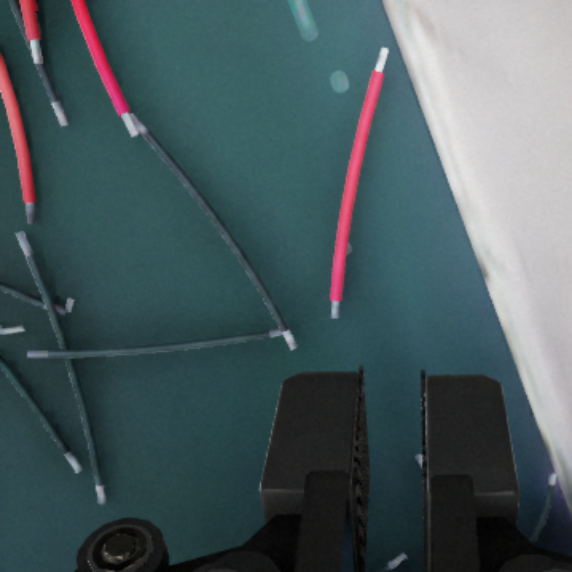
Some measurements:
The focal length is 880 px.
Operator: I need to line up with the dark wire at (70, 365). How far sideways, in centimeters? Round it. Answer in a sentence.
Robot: The arm's lateral step to align the jaws with the dark wire at (70, 365) is 6 cm left.
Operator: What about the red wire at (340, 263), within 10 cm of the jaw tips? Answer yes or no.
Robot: Yes.
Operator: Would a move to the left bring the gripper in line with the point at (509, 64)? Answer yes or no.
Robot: No.
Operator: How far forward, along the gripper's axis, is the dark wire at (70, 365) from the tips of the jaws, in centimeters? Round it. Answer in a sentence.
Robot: Looking down the gripper's axis, the fingertips are behind the dark wire at (70, 365) by 5 cm.
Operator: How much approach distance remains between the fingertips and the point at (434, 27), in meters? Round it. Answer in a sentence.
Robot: Only counting the approach direction, the point at (434, 27) is forward of the fingertip plane by 0.09 m.
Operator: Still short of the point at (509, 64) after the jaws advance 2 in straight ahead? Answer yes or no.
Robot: Yes.
